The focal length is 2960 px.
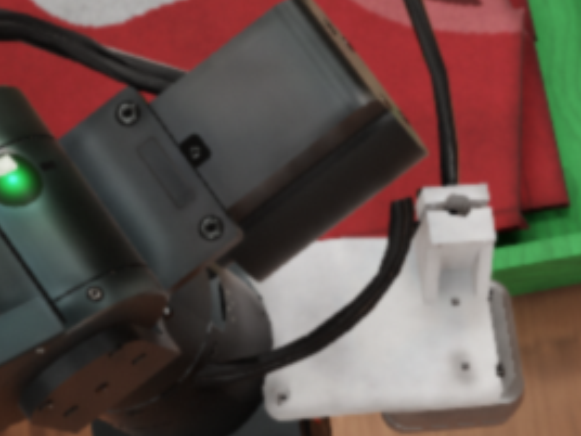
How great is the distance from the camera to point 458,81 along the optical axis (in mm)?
1104

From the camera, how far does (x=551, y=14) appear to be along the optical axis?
112.9 cm

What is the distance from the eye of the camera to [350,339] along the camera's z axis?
86.6 centimetres

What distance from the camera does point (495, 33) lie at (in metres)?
1.111

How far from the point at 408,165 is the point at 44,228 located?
124 millimetres

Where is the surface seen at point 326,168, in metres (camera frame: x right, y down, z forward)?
(0.009, -0.013, 0.783)

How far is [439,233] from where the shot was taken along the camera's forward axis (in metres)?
0.854

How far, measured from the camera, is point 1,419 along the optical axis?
73.8 cm

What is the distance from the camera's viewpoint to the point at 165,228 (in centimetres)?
76.7

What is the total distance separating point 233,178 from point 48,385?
8.1 cm

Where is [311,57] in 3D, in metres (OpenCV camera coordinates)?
(0.005, -0.041, 0.765)

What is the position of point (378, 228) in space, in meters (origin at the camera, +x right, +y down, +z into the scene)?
(0.032, 0.004, 1.084)

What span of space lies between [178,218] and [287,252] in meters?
0.044

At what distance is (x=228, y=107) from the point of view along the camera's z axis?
0.767 meters

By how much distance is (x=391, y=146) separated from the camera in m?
0.786
